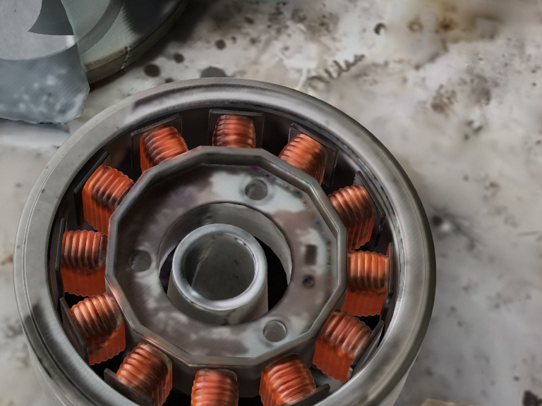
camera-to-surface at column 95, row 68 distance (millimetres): 516
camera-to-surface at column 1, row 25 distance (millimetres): 519
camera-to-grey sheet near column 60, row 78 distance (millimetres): 512
